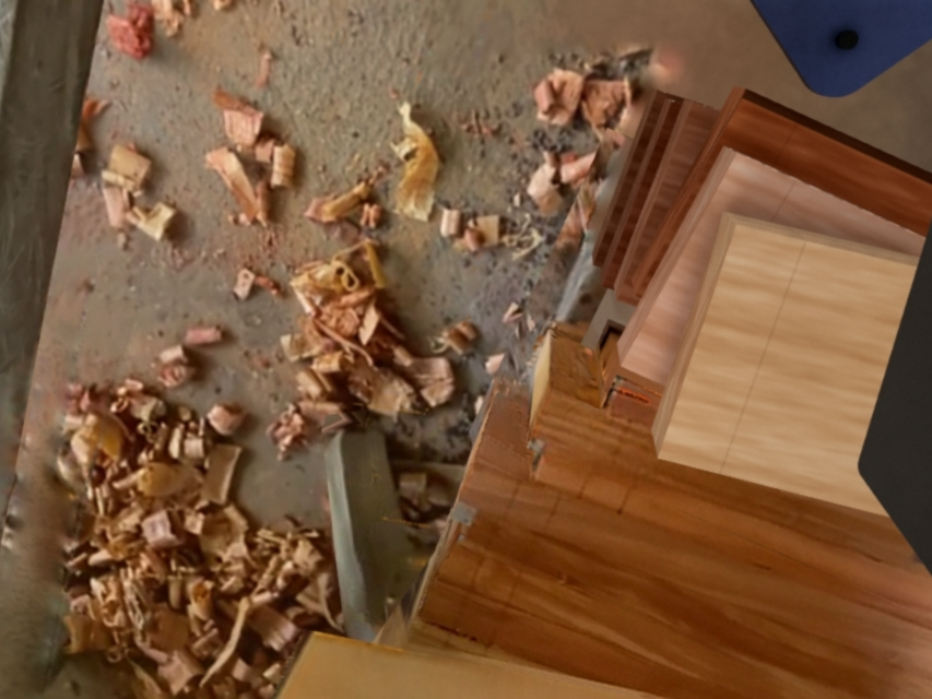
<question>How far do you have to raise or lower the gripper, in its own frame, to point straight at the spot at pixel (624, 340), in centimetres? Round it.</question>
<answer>down 11 cm</answer>
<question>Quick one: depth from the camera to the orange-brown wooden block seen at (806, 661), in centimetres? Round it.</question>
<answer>35 cm</answer>
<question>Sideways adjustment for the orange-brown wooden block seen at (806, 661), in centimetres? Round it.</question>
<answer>right 15 cm</answer>
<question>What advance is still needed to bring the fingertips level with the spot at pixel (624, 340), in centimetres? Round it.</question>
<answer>19 cm</answer>
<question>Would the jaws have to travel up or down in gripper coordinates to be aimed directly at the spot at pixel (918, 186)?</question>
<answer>down</answer>
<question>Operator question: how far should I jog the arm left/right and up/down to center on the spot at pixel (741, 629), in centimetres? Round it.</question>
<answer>right 13 cm; down 24 cm</answer>
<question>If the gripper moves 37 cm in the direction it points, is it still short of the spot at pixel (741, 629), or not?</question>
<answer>nope</answer>
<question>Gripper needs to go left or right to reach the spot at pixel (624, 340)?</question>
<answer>right</answer>
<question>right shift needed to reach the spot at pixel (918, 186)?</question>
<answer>yep</answer>
